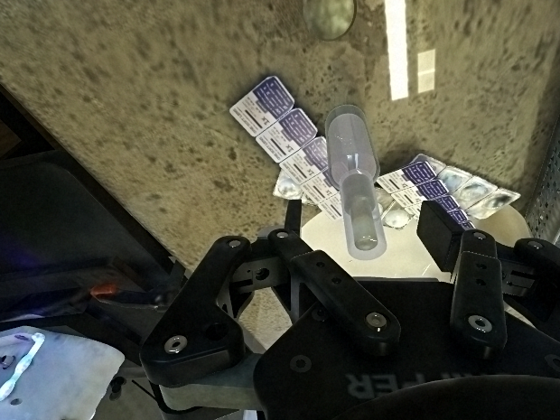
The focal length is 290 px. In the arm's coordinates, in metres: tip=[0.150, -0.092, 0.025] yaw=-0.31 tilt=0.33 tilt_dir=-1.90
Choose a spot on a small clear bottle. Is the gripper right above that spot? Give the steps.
Small clear bottle: pixel (344, 130)
Where the gripper would land: (353, 185)
Offset right in the image ≈ -0.005 m
Offset up in the image ≈ 0.017 m
Image right, in the arm's axes = (cos(yaw), sin(yaw)) = (cos(-0.31), sin(-0.31)) = (0.952, -0.305)
Image up, in the arm's axes = (-sin(yaw), cos(yaw)) = (0.305, 0.952)
Move = offset right × image right + offset up × image up = -0.005 × (0.952, -0.305) + 0.017 × (0.305, 0.952) = (0.000, 0.018) m
Target = tip + move = (0.150, -0.092) + (0.000, 0.018) = (0.150, -0.074) m
Length of the move = √(0.000² + 0.018²) = 0.018 m
Lined up (within 0.02 m)? 0.018 < 0.02, so yes
